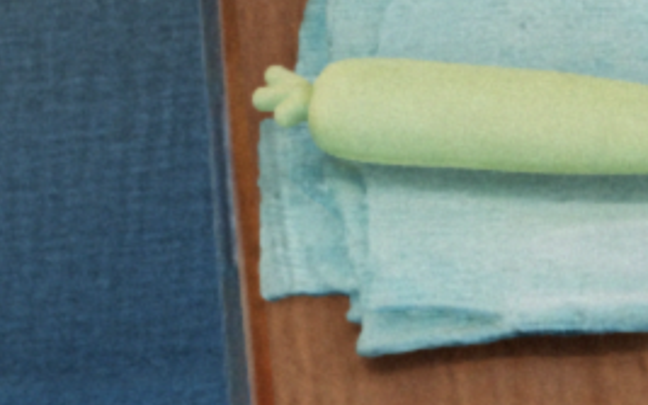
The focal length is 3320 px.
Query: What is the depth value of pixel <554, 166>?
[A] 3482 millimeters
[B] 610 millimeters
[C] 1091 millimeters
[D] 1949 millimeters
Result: [B]
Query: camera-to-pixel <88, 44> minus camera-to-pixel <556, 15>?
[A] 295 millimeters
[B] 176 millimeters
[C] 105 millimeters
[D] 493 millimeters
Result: [B]
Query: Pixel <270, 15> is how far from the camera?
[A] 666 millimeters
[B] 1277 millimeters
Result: [A]
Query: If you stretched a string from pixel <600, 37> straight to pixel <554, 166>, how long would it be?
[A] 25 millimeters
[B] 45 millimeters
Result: [B]
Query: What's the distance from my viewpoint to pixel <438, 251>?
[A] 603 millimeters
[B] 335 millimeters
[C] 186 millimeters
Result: [A]
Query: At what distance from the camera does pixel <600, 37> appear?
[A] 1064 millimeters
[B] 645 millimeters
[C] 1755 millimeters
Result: [B]
